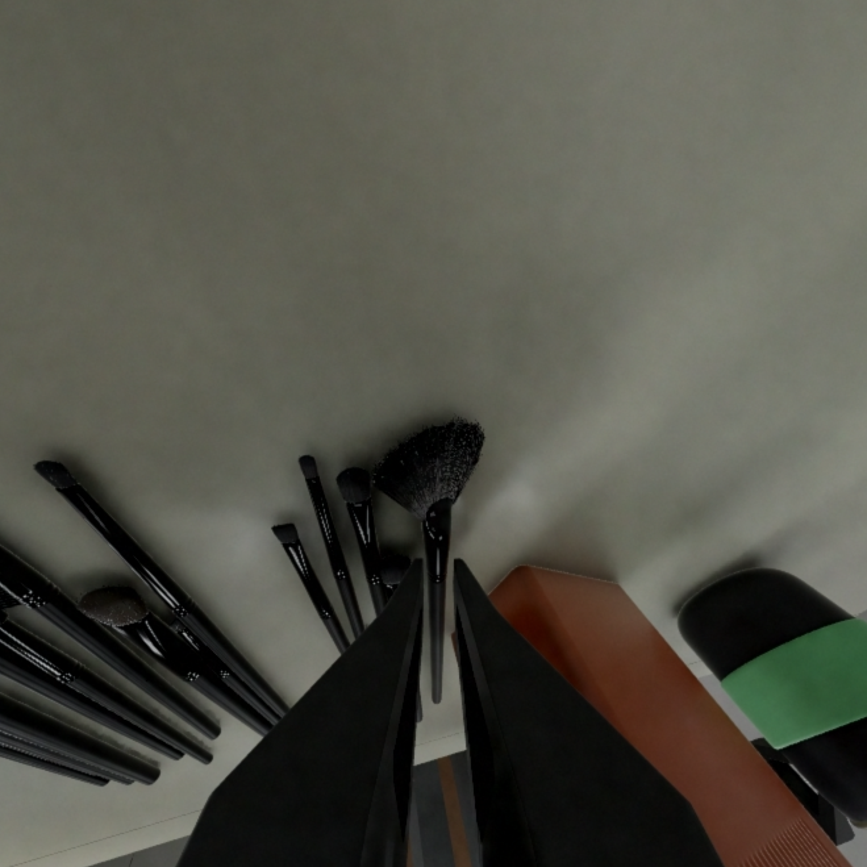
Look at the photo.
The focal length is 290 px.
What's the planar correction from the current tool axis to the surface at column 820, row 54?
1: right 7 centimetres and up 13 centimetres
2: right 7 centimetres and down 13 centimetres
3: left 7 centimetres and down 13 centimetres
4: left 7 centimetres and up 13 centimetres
1: right 7 centimetres and up 13 centimetres
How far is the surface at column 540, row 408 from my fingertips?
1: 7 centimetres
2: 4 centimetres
1: 7 centimetres
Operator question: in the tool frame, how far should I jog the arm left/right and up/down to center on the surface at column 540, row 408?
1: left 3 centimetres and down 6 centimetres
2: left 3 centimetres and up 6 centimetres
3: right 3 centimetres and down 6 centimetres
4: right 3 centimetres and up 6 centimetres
4: right 3 centimetres and up 6 centimetres
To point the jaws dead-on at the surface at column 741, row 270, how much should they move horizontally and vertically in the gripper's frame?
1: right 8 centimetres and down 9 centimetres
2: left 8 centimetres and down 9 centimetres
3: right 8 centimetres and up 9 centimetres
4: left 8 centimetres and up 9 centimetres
3: right 8 centimetres and up 9 centimetres
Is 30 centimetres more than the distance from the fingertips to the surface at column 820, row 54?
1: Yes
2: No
1: Yes
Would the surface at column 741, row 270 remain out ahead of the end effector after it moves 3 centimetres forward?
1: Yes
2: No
2: No
